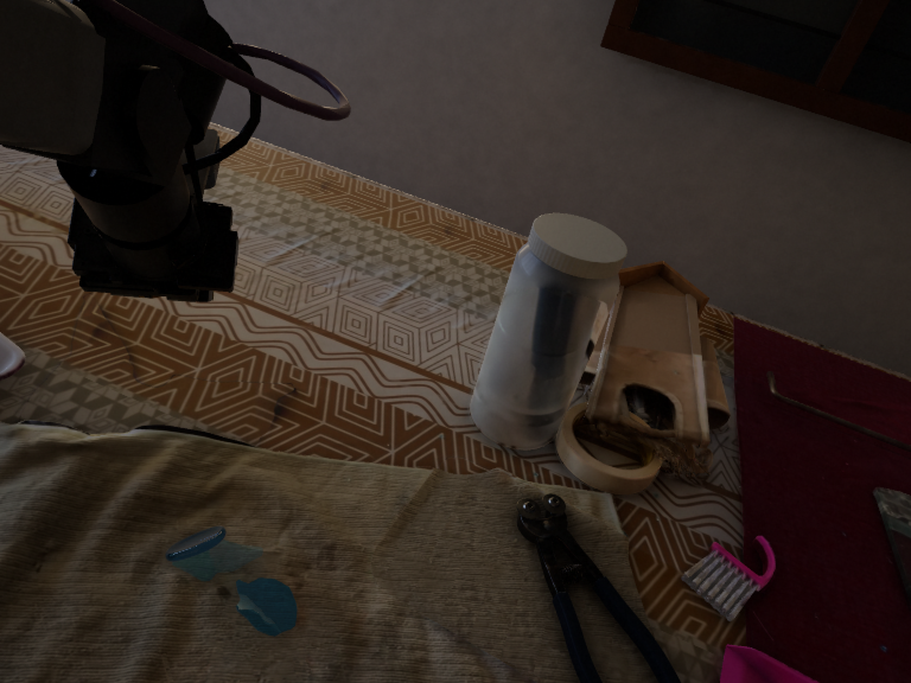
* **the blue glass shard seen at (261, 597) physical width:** 3.9 centimeters
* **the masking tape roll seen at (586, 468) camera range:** 60.0 centimeters
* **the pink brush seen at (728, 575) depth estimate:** 54.7 centimeters
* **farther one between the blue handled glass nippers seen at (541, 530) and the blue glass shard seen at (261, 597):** the blue handled glass nippers
